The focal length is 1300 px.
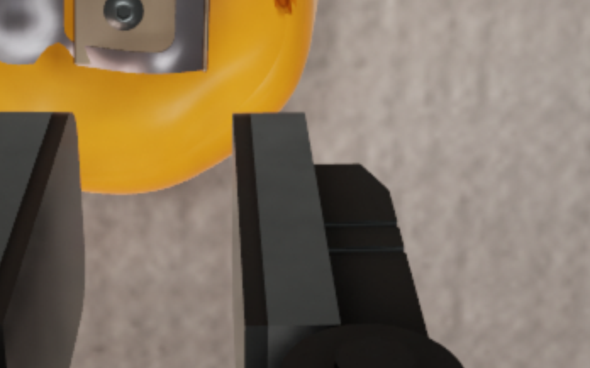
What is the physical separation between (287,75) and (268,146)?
89 mm

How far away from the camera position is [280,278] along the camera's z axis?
0.310 feet

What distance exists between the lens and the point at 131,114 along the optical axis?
0.197m

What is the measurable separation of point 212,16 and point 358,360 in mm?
119

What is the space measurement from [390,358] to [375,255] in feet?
0.077

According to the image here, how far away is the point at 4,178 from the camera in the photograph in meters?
0.107

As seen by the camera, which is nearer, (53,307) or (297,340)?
(297,340)

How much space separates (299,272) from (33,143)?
30mm

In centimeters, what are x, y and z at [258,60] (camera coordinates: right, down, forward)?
(-0.6, -1.9, 19.7)

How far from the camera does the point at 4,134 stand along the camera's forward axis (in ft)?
0.373

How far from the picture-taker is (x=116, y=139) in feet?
0.654

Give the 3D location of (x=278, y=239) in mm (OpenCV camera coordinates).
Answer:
(-1, 4, 99)

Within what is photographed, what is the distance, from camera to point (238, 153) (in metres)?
0.112

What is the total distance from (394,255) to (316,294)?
0.014 m

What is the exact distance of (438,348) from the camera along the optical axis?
8.6 centimetres

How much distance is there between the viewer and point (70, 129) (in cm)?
11.9

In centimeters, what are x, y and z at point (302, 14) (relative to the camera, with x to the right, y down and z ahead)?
(0.1, -2.6, 19.8)

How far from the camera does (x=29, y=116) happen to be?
0.117m
